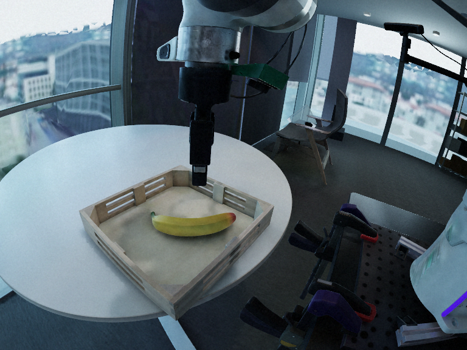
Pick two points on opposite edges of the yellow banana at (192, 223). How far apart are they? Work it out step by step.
Physical span ≈ 15.8 cm
Edge pixels: (152, 223), (230, 224)
Span in pixels = sqrt((230 - 152)^2 + (224 - 223)^2) = 78 px
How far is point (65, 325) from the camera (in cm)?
73.2
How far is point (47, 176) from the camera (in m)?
0.559
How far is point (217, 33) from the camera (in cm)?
23.9
